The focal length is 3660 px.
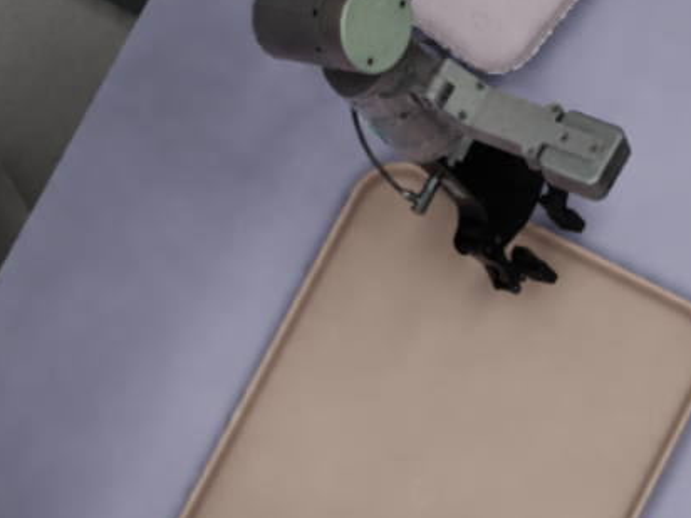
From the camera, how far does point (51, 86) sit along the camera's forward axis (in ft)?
9.123

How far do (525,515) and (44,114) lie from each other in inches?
24.17

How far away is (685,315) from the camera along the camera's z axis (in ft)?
7.763

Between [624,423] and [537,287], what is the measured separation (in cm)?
10.5

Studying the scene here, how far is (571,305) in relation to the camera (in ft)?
7.783

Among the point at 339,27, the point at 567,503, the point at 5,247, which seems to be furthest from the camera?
the point at 5,247

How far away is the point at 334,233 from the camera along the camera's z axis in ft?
7.788

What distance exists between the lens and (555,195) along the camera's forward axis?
7.690ft

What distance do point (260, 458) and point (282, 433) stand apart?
0.070ft

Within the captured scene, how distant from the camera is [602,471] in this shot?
235.2 centimetres

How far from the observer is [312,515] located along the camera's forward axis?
2353mm

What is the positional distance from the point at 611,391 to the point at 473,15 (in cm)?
26.5

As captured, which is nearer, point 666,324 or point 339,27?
point 339,27

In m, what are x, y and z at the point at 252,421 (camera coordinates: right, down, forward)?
(-0.060, 0.105, 2.365)

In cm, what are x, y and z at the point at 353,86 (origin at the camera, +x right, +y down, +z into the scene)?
(0.5, -10.4, 219.7)

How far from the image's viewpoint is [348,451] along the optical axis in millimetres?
2360

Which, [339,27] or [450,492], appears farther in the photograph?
[450,492]

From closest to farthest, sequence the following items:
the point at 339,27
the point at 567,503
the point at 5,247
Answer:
the point at 339,27, the point at 567,503, the point at 5,247

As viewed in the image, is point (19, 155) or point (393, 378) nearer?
point (393, 378)

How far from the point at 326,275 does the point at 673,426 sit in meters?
0.245

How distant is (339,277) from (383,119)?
19.6 cm

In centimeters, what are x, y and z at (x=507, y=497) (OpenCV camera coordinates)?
(10.4, 15.3, 235.1)

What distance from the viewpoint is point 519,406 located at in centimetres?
236.1
